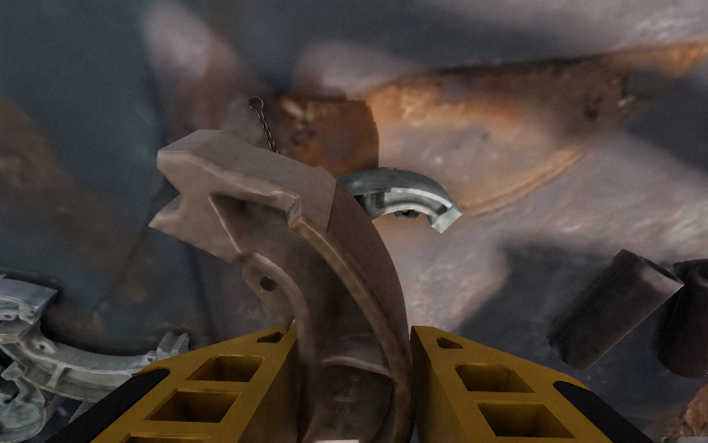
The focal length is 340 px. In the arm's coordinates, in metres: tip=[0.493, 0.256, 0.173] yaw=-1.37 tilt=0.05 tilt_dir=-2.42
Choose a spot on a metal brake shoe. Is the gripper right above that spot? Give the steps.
Metal brake shoe: at (29, 305)
Where the gripper would land: (357, 190)
Gap right in the image ≈ -0.206 m
Gap up in the image ≈ -0.075 m
Image right, in the arm's axes = (cos(yaw), sin(yaw)) = (cos(-1.37), sin(-1.37)) = (0.199, -0.980)
Image up, in the arm's axes = (-sin(yaw), cos(yaw)) = (0.980, 0.199)
Move = gap right × image right + gap up × image up = -0.206 × (0.199, -0.980) + (-0.075) × (0.980, 0.199) = (-0.114, 0.187) m
Goal = tip + move = (0.493, 0.256) + (-0.114, 0.187) = (0.379, 0.443) m
Length of the move = √((-0.114)² + 0.187²) = 0.219 m
Lined up (within 0.02 m)? 0.219 ≥ 0.02, so no
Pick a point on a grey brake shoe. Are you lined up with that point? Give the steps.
Grey brake shoe: at (444, 212)
Where the gripper would land: (357, 190)
Gap right in the image ≈ 0.046 m
Gap up in the image ≈ -0.010 m
Image right, in the arm's axes = (cos(yaw), sin(yaw)) = (cos(-1.37), sin(-1.37)) = (0.199, -0.980)
Image up, in the arm's axes = (-sin(yaw), cos(yaw)) = (0.980, 0.199)
Move = gap right × image right + gap up × image up = 0.046 × (0.199, -0.980) + (-0.010) × (0.980, 0.199) = (-0.001, -0.047) m
Goal = tip + move = (0.493, 0.256) + (-0.001, -0.047) = (0.492, 0.209) m
Length of the move = √((-0.001)² + (-0.047)²) = 0.047 m
Lined up (within 0.02 m)? 0.047 ≥ 0.02, so no
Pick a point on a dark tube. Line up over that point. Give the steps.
Dark tube: at (623, 292)
Where the gripper would land: (357, 190)
Gap right in the image ≈ 0.162 m
Gap up in the image ≈ -0.066 m
Image right, in the arm's axes = (cos(yaw), sin(yaw)) = (cos(-1.37), sin(-1.37)) = (0.199, -0.980)
Image up, in the arm's axes = (-sin(yaw), cos(yaw)) = (0.980, 0.199)
Move = gap right × image right + gap up × image up = 0.162 × (0.199, -0.980) + (-0.066) × (0.980, 0.199) = (-0.032, -0.172) m
Goal = tip + move = (0.493, 0.256) + (-0.032, -0.172) = (0.461, 0.084) m
Length of the move = √((-0.032)² + (-0.172)²) = 0.175 m
Already lined up (within 0.02 m)? 0.175 ≥ 0.02, so no
